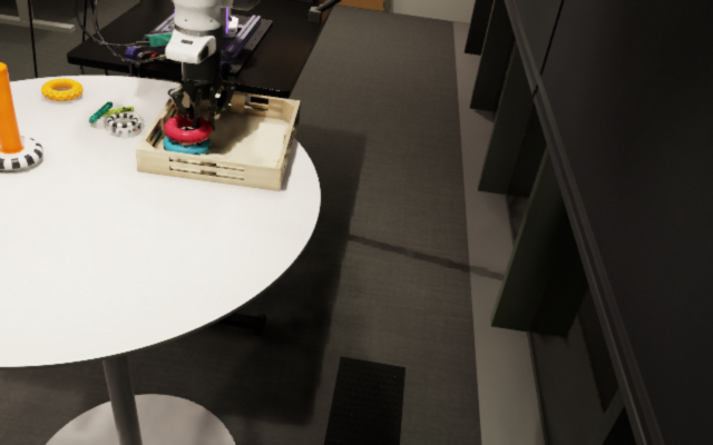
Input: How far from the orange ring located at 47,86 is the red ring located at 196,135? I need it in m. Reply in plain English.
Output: ~0.43 m
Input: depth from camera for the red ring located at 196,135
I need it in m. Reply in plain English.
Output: 1.28 m from the camera.
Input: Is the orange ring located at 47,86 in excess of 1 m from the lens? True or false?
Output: true
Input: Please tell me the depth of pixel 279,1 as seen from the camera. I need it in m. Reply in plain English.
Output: 2.28 m or so.
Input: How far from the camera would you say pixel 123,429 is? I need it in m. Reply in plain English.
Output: 1.65 m.
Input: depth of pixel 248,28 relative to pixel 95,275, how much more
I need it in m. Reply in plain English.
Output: Looks like 0.89 m.
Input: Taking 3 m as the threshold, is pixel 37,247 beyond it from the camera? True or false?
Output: false
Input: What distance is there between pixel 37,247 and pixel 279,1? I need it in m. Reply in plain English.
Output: The distance is about 1.51 m.
